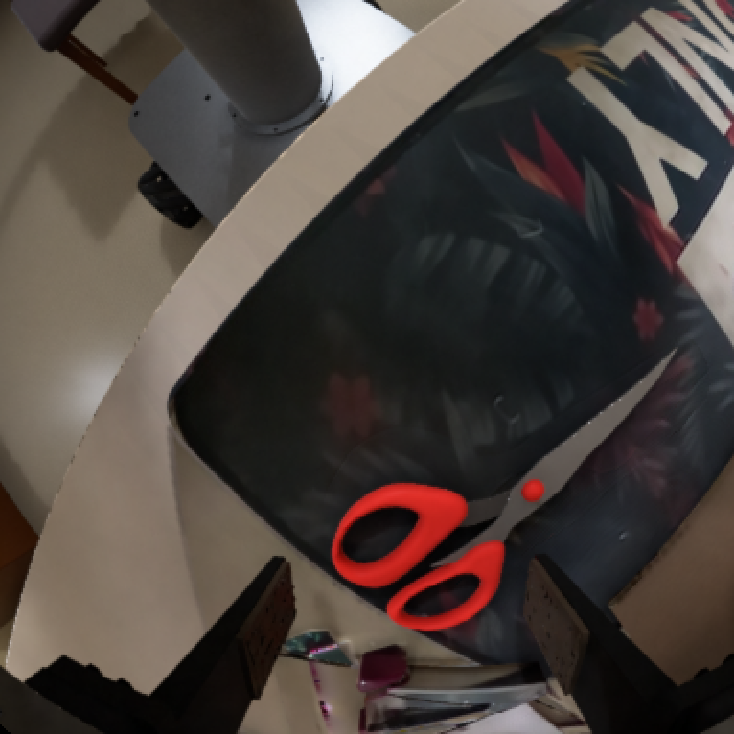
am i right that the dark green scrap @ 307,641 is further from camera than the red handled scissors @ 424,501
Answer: yes
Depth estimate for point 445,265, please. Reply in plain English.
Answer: About 124 mm from the camera.
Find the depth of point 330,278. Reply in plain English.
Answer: That's 128 mm.
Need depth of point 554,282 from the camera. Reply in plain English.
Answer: It's roughly 121 mm from the lens.
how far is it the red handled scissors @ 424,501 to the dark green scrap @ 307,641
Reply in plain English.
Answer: Approximately 100 mm.
